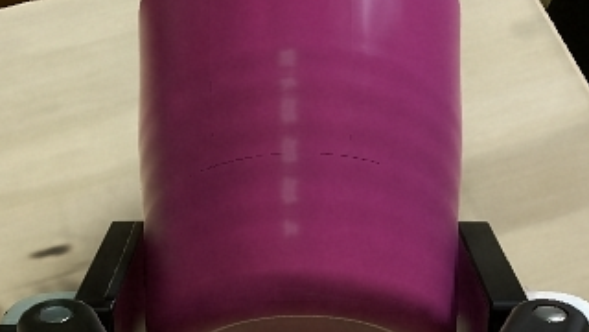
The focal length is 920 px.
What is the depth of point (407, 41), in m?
0.18
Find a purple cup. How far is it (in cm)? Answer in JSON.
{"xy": [256, 159], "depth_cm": 15.8}
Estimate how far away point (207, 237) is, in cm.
15.5
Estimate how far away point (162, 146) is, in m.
0.17
